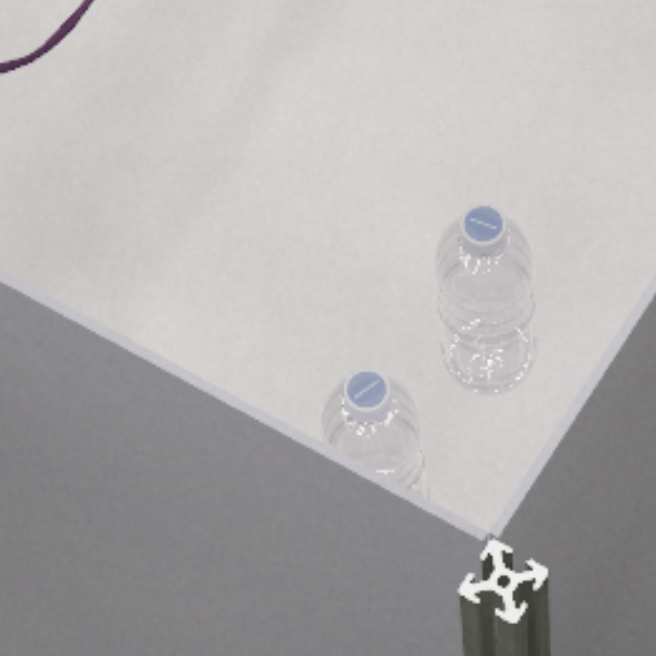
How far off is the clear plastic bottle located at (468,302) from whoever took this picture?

approximately 2.98 m

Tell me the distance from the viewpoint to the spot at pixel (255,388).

approximately 3.13 m

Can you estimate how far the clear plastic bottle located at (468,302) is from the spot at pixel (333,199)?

approximately 0.23 m

